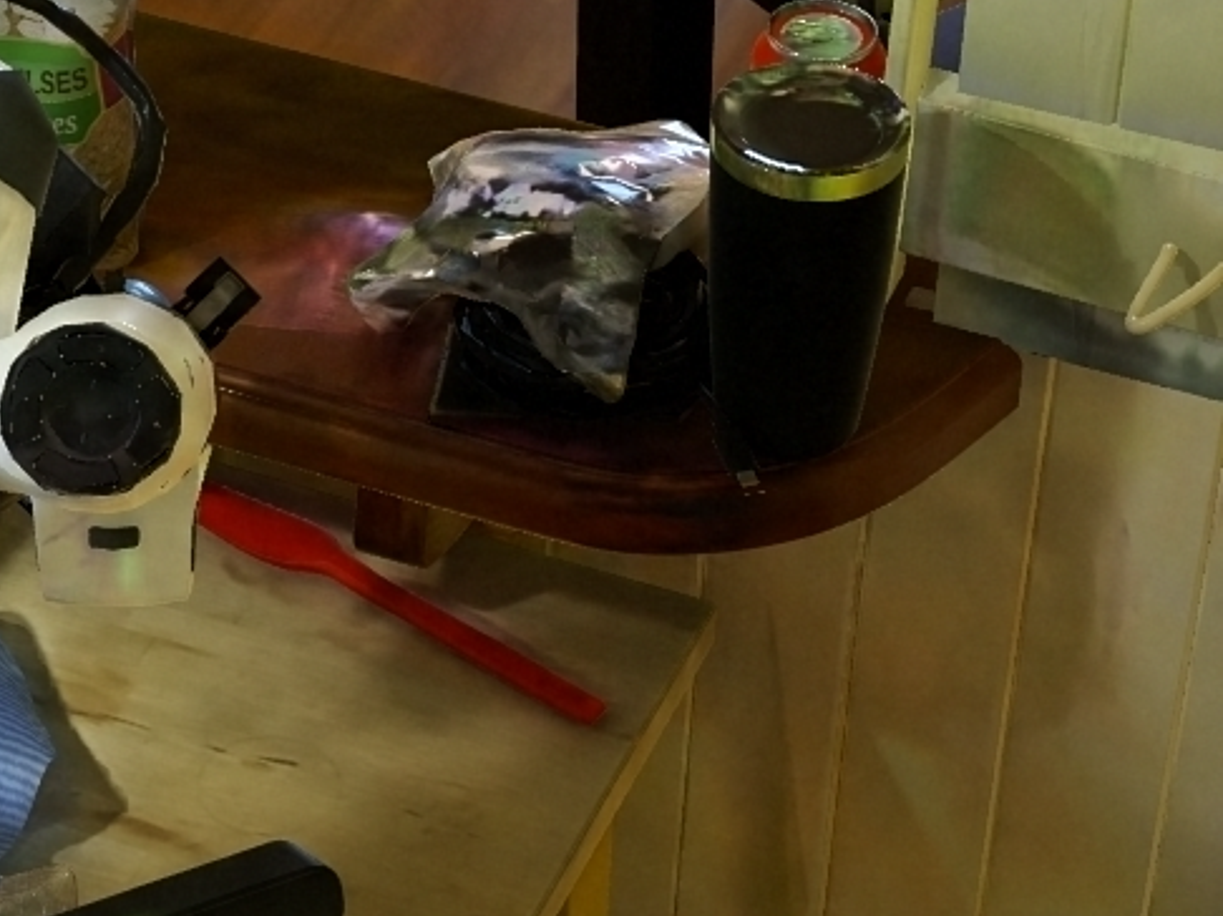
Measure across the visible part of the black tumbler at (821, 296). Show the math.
True size: about 8.1 cm
Edges: (707, 286), (885, 302)
Size in pixels = sqrt((885 - 707)^2 + (302 - 286)^2) = 179 px
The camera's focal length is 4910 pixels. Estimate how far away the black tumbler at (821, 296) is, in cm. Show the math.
Depth = focal length * true size / size in pixels = 4910 * 8.1 / 179 = 222.2 cm
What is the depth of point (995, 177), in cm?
228.8
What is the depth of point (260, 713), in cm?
236.9
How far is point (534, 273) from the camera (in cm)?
227.4
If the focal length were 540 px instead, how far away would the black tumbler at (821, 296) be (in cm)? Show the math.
Depth = focal length * true size / size in pixels = 540 * 8.1 / 179 = 24.4 cm
